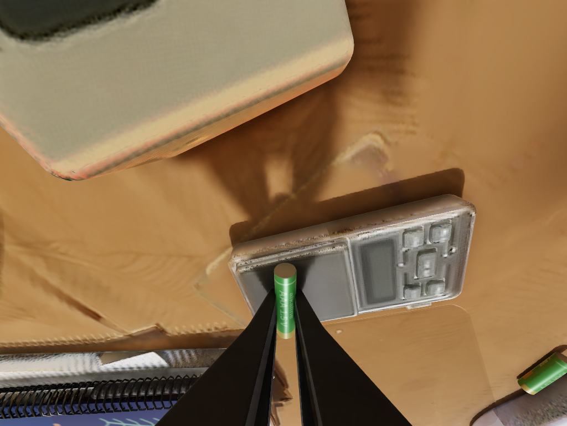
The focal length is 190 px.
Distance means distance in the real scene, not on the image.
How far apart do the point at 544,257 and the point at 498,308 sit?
44mm

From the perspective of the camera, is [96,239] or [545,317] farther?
[545,317]

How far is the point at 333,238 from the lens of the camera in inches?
3.68

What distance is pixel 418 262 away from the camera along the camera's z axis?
9.7 centimetres

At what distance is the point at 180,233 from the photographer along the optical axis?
4.30 inches

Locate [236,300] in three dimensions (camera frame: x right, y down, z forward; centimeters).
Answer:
(-3.2, 5.9, 13.2)

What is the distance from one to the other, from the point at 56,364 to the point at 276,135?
0.790 feet

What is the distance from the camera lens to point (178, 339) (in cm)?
15.1

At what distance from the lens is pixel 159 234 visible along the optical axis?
11.0 centimetres

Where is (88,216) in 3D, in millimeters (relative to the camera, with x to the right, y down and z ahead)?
(-105, 2, 105)

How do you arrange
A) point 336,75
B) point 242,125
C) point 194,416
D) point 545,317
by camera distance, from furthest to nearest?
1. point 545,317
2. point 242,125
3. point 336,75
4. point 194,416

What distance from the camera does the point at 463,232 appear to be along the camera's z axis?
0.092 metres

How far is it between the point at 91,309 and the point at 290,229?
0.153 meters

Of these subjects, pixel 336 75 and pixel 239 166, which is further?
pixel 239 166

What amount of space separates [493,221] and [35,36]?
0.576 ft

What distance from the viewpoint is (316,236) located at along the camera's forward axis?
3.73 inches

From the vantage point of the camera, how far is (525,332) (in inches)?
5.71
